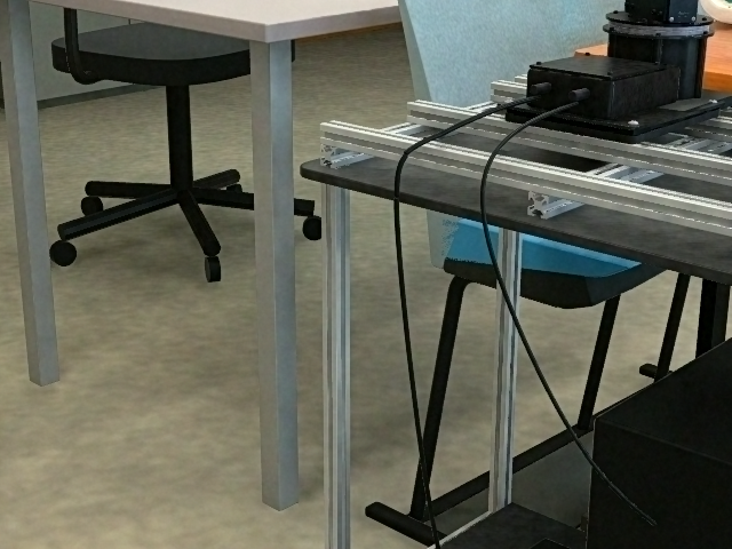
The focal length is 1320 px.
Estimate the extra distance from the camera to pixel (626,329) compared with pixel (255,63).
=> approximately 0.85 meters
From where this photo was taken, how far away is pixel (61,464)?
=> approximately 2.00 meters
Give me the range from the camera to pixel (204,185).
=> approximately 3.08 meters
Give me the depth of pixel (21,538).
=> approximately 1.80 meters
How far from pixel (21,538) is pixel (255,63)?
=> approximately 0.72 meters
Depth estimate for pixel (424,102), please.
=> approximately 1.28 meters
Pixel (626,329) from pixel (61,464), distance?
=> approximately 1.11 meters
Camera distance of pixel (308,206)?
=> approximately 3.00 meters
